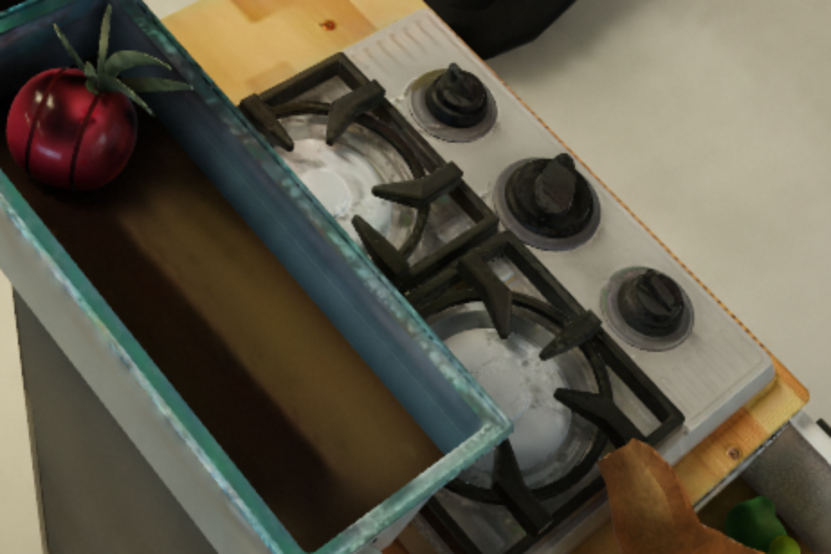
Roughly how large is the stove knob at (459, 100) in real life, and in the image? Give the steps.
True size ≈ 3.6 cm
Endpoints: (436, 77), (481, 122)
Size in pixels = √((481 - 436)² + (122 - 77)²) = 64 px
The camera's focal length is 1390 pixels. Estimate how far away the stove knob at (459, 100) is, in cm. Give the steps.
Depth = focal length × true size / size in pixels = 1390 × 3.6 / 64 = 78.2 cm
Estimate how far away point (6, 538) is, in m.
1.19
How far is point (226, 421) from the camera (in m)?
0.53
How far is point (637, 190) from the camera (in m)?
1.53
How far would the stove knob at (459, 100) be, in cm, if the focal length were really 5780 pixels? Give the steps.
Depth = focal length × true size / size in pixels = 5780 × 3.6 / 64 = 325.1 cm
